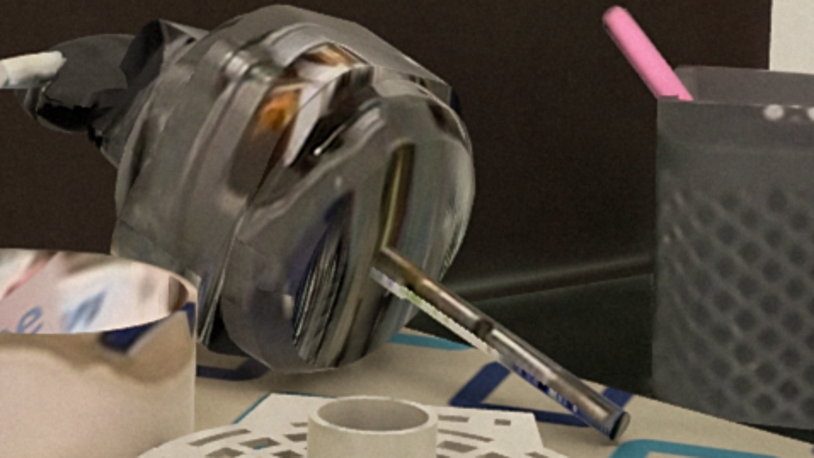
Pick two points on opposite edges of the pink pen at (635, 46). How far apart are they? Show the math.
Actual span ≈ 4.0 cm
Edge pixels: (608, 9), (672, 95)
Span in the image = √((672 - 608)² + (95 - 9)²) = 107 px
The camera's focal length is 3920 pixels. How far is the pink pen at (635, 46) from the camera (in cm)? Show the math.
Distance from the camera = focal length · actual span / span in the image = 3920 · 4.0 / 107 = 146.5 cm
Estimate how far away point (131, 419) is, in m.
0.926
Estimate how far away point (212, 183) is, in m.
0.987
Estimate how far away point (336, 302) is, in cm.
99.8
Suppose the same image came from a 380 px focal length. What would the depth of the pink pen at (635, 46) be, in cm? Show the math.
Distance from the camera = focal length · actual span / span in the image = 380 · 4.0 / 107 = 14.2 cm
